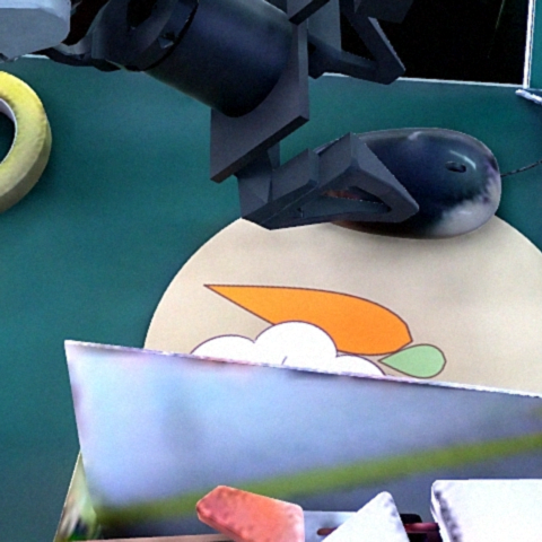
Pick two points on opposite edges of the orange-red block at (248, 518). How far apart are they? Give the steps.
Actual size ~ 4.5 cm
Endpoints: (196, 504), (304, 533)
Apparent size = sqrt((304 - 196)**2 + (533 - 504)**2) = 112 px
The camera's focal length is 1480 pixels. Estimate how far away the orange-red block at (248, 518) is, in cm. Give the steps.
Depth = focal length * actual size / apparent size = 1480 * 4.5 / 112 = 59.5 cm
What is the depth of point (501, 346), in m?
0.768
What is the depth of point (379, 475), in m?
0.649
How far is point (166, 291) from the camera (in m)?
0.793
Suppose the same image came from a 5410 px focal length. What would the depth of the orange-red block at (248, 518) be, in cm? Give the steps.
Depth = focal length * actual size / apparent size = 5410 * 4.5 / 112 = 217.4 cm
